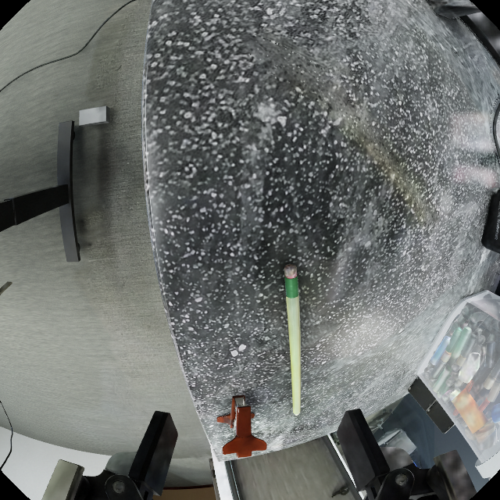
Considering the spot at (259,213) and the spot at (273,285), the one nearest the gripper tips turns out to be the spot at (273,285).
In the wrist camera image, the vertical offset of the spot at (211,333) from the gripper's pointing line is 1.8 centimetres up.
Looking down the gripper's axis, the fingertips are behind the spot at (211,333) by 4.6 centimetres.
Measured along the approach axis, the fingertips are short of the pencil located at (295,366) by 5.7 centimetres.
